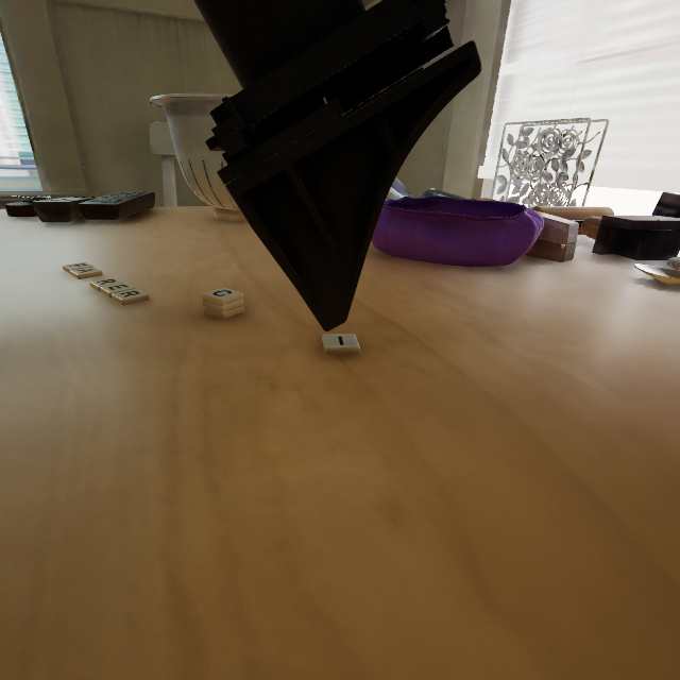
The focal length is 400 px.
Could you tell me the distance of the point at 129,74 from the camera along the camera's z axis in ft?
3.856

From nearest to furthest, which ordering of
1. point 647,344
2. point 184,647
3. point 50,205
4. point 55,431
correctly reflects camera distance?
point 184,647
point 55,431
point 647,344
point 50,205

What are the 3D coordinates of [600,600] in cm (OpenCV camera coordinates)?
(6.3, 6.3, 9.5)

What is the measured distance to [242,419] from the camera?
15.6cm

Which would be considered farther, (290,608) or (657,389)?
(657,389)

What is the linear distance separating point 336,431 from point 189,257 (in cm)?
30.7

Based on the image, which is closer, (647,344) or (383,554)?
(383,554)

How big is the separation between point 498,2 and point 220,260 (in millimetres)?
834

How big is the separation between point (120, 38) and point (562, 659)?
5.110 feet

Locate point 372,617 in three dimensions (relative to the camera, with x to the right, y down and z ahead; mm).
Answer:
(7, 63, 90)

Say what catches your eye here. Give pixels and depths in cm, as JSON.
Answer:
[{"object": "purple pouch", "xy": [475, 238], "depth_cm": 38.6}, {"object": "metal rose napkin holder", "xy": [500, 189], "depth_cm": 70.3}]

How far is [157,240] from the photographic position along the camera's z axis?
463 millimetres

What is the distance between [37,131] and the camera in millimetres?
1131

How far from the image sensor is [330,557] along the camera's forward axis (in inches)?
4.08

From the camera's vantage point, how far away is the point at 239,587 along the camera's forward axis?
0.096m

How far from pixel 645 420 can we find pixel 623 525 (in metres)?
0.069

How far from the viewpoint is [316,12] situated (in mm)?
135

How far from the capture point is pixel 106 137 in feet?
3.982
